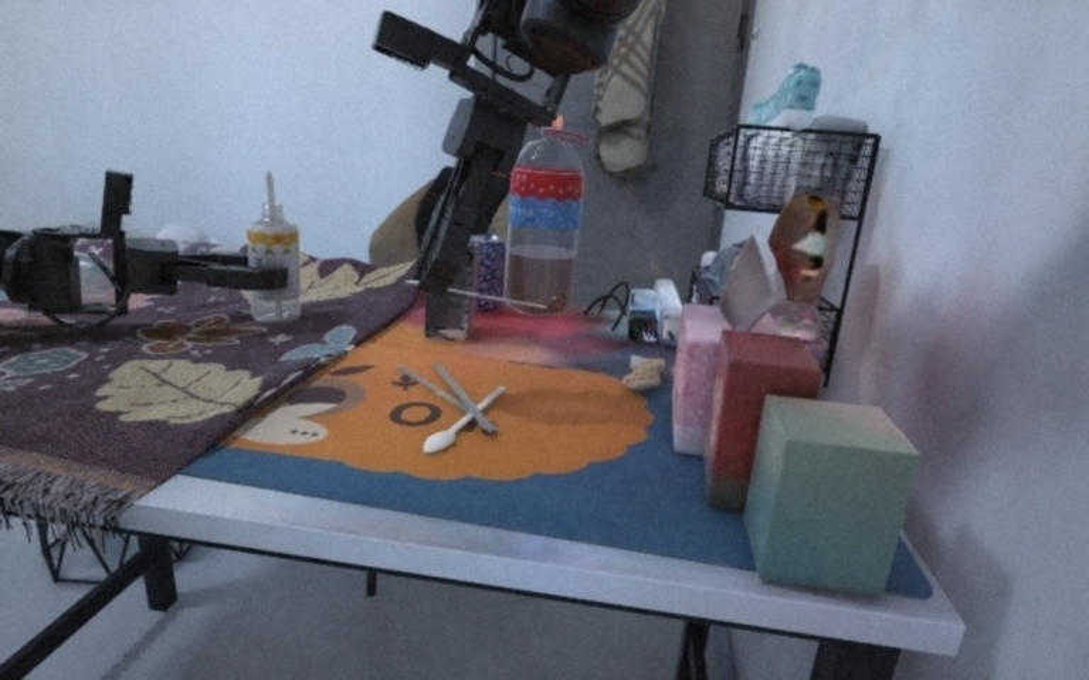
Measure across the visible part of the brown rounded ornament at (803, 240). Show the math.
Real size ≈ 11.2 cm
Endpoints: (789, 300), (814, 195)
Size in the image = √((814 − 789)² + (300 − 195)²) = 108 px
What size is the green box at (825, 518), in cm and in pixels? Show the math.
Real size ≈ 12.4 cm
Endpoints: (814, 586), (846, 404)
Size in the image = √((846 − 814)² + (586 − 404)²) = 185 px
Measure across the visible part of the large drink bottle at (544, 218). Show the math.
Real size ≈ 27.4 cm
Endpoints: (535, 315), (553, 127)
Size in the image = √((553 − 535)² + (315 − 127)²) = 189 px
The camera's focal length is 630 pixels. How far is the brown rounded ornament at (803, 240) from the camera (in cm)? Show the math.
Distance = focal length × real size / size in the image = 630 × 11.2 / 108 = 65.3 cm
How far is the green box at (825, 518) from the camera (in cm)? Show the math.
Distance = focal length × real size / size in the image = 630 × 12.4 / 185 = 42.2 cm
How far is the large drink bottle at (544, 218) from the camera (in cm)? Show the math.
Distance = focal length × real size / size in the image = 630 × 27.4 / 189 = 91.3 cm
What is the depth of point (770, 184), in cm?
71.0
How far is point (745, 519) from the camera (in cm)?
48.0
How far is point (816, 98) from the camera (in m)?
0.676
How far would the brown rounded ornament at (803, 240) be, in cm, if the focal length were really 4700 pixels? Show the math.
Distance = focal length × real size / size in the image = 4700 × 11.2 / 108 = 487.4 cm
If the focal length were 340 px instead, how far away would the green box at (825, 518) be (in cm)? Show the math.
Distance = focal length × real size / size in the image = 340 × 12.4 / 185 = 22.8 cm
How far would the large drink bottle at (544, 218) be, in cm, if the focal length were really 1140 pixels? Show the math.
Distance = focal length × real size / size in the image = 1140 × 27.4 / 189 = 165.3 cm
